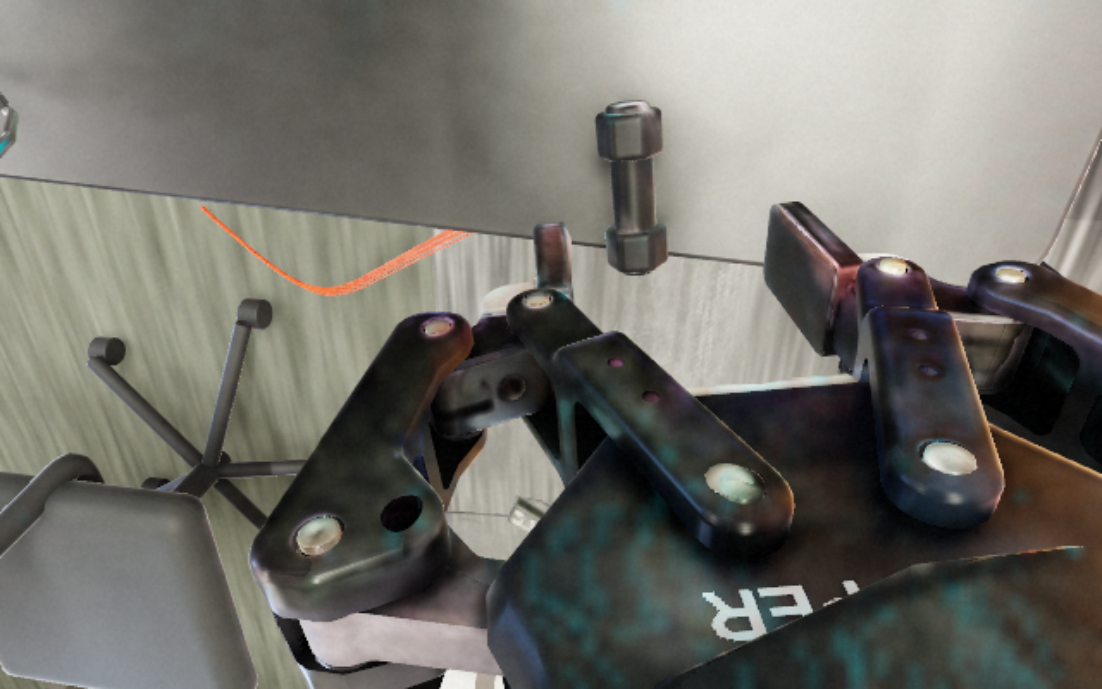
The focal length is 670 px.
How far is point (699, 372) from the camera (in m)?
1.165
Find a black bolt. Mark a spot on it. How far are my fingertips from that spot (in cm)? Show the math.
Where the fingertips would meet: pixel (663, 243), depth ≈ 17.1 cm
Black bolt: pixel (641, 236), depth ≈ 21.6 cm
Ahead = object depth - fingertip depth = 21.6 - 17.1 = 4.5 cm
Right of the fingertips ≈ 0.0 cm
Down from the fingertips ≈ -0.9 cm
Straight-line distance = √(ahead² + right² + down²) = √(4.5² + 0.0² + (-0.9)²) = 4.6 cm
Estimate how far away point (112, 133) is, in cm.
24.7
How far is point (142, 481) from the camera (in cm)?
151.4
